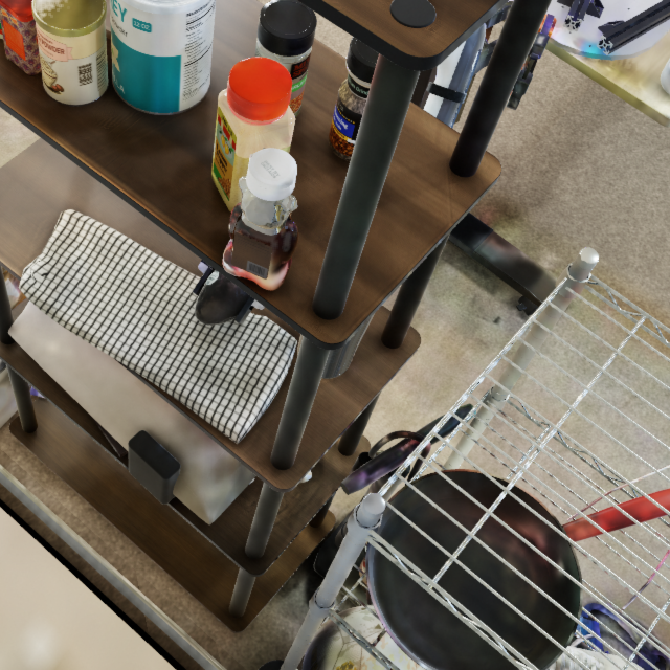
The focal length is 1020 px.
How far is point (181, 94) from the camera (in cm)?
100.8
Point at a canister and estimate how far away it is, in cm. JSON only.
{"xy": [149, 56], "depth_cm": 95.8}
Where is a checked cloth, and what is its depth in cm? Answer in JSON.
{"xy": [105, 263], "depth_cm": 133.1}
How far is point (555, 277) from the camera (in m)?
2.205
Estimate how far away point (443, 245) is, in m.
1.130
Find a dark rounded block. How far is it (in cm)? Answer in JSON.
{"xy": [146, 466], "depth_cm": 147.6}
